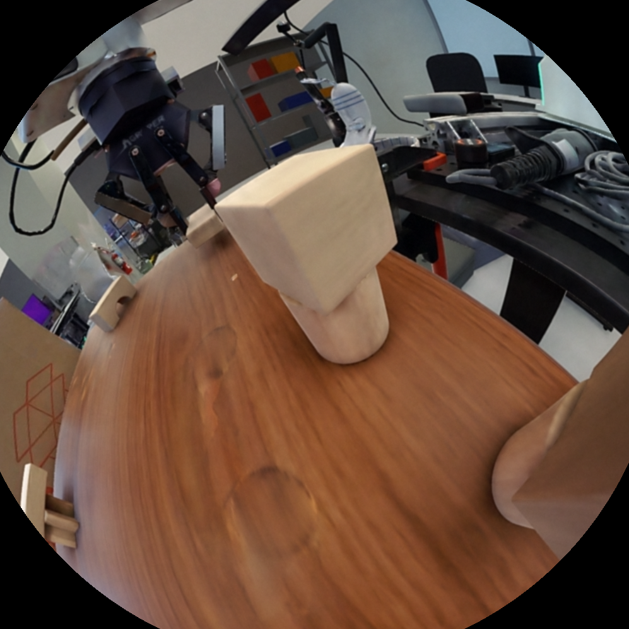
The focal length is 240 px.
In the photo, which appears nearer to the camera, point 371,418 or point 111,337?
point 371,418

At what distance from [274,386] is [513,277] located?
0.914ft

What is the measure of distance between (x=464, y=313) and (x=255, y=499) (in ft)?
0.30

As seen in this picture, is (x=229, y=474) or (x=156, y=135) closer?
(x=229, y=474)

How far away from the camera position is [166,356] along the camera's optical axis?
124 mm

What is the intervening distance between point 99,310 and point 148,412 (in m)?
0.17

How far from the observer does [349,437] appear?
63mm

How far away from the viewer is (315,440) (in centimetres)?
6.6

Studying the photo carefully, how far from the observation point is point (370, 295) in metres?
0.06

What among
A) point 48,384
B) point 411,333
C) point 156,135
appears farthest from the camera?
point 48,384

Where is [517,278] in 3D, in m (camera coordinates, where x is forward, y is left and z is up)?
(0.202, -0.228, 0.040)

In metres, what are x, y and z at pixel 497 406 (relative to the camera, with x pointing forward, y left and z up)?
(0.051, -0.051, -0.026)

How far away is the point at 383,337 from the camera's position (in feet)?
0.25

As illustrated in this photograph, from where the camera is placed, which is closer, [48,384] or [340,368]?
[340,368]

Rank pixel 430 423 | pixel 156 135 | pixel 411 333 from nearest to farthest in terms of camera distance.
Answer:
pixel 430 423 < pixel 411 333 < pixel 156 135

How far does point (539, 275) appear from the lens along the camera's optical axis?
0.17 meters

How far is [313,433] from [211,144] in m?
0.23

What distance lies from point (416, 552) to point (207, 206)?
0.28m

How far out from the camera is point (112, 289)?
203 mm

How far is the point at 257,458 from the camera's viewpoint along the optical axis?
0.07 metres

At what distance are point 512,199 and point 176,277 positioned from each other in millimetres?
296

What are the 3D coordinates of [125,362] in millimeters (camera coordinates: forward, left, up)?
(143, 145, -37)

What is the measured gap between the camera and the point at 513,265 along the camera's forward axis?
0.20 meters
